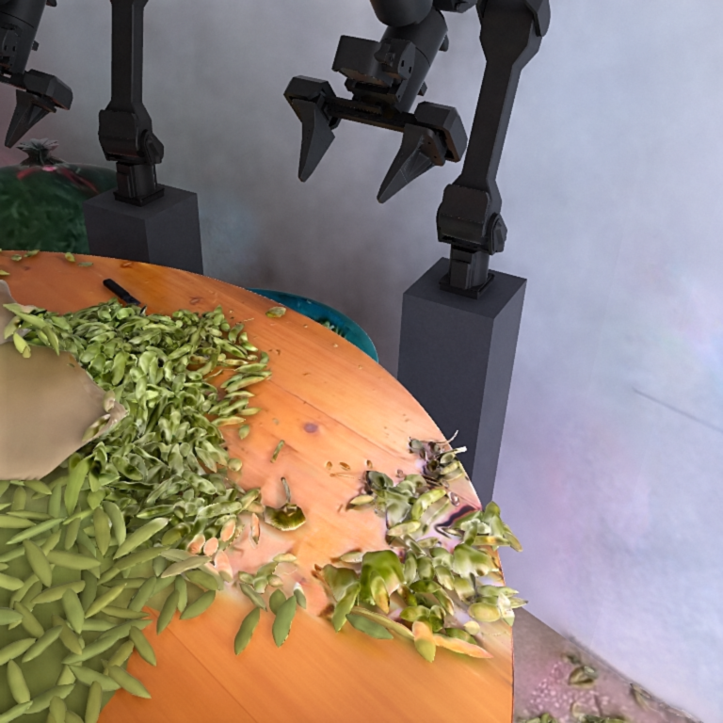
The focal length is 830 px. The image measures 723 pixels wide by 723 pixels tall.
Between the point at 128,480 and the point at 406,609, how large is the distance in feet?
1.004

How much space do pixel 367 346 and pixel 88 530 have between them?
54.0 cm

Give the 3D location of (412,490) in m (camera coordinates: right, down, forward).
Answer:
(0.052, 0.130, 0.836)

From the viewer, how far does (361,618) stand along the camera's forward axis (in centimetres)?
68.5

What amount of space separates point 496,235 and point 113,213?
2.202 ft

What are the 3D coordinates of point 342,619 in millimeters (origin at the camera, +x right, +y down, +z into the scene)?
(-16, 215, 690)

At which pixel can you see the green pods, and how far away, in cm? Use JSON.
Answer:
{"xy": [385, 565], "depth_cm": 73.6}

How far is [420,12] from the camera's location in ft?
2.570

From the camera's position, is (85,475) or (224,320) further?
(224,320)

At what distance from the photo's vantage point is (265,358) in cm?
102.4

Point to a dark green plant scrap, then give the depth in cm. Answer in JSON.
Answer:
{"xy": [274, 519], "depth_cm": 79.1}

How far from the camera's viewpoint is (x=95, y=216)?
1.434 metres

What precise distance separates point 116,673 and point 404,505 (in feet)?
1.008

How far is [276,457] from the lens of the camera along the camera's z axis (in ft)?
2.864

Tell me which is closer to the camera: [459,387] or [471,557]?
[471,557]

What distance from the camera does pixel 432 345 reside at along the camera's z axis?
1.215 meters

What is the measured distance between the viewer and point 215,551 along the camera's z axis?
2.437 feet

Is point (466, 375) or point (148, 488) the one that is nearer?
point (148, 488)

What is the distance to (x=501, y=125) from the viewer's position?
1090 mm
